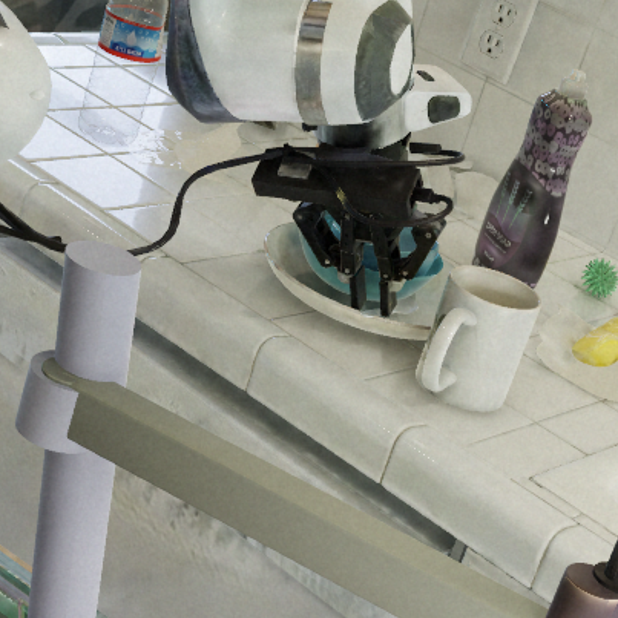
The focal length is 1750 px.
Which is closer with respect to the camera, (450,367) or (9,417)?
(450,367)

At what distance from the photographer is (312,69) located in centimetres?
129.0

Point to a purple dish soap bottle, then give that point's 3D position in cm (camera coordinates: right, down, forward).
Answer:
(506, 249), at (19.5, -5.9, 172.8)

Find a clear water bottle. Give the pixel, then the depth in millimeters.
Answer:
[135,51], 1783 millimeters

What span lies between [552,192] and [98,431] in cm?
101.5

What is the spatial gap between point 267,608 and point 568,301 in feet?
1.605

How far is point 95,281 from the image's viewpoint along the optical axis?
72.8 cm

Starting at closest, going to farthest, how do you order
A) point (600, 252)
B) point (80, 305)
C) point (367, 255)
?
point (80, 305) < point (367, 255) < point (600, 252)

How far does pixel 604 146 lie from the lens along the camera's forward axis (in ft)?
6.485

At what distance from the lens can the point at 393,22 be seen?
1.311m

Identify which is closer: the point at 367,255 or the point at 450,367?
the point at 450,367

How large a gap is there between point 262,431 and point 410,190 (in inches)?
10.87

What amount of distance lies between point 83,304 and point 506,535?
2.283 feet

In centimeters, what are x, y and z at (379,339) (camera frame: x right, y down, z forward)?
(6.3, 2.8, 157.7)

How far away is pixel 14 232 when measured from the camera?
1.305 metres

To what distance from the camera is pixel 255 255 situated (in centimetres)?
167.2

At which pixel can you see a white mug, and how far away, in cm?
(502,321), 145.8 cm

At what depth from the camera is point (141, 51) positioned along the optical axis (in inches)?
70.26

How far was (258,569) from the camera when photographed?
1541mm

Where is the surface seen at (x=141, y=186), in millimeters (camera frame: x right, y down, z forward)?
(-167, -122, 1750)
